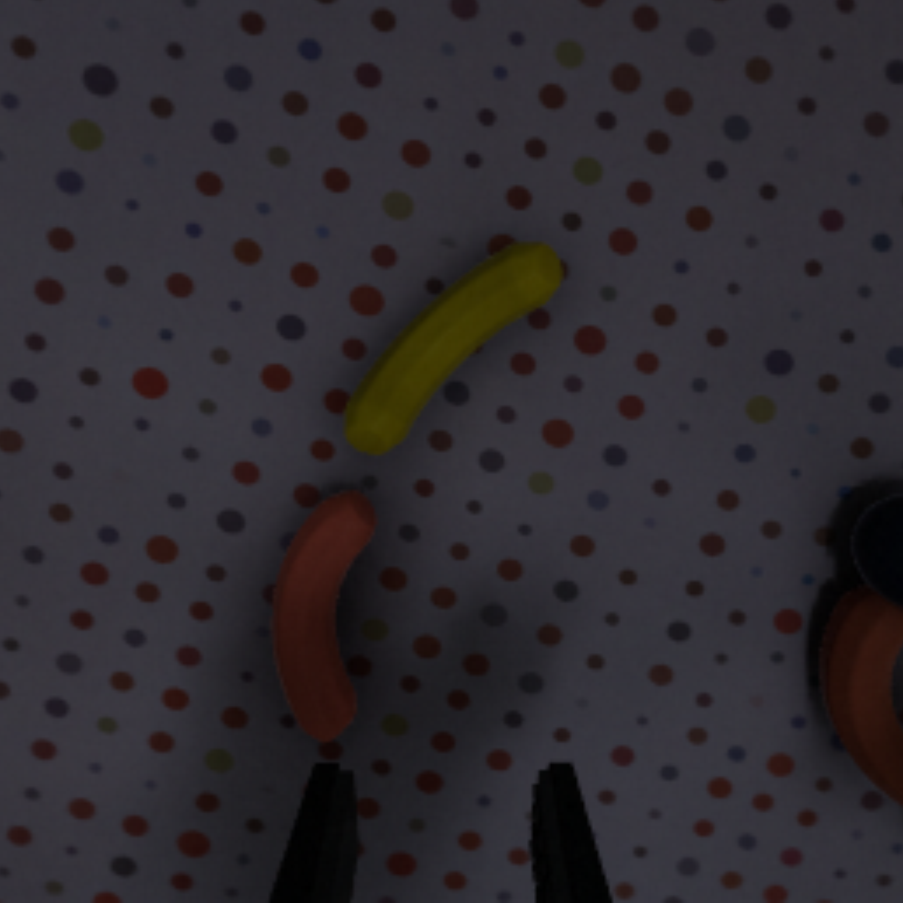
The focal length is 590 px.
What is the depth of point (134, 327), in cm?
17.6
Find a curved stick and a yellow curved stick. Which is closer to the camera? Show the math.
Curved stick: pixel (859, 701), depth: about 18.0 cm
Yellow curved stick: pixel (523, 274), depth: about 15.5 cm
Comparison: 15.5 < 18.0
Closer to the camera: yellow curved stick
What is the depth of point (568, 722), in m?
0.197
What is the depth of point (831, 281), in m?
0.184
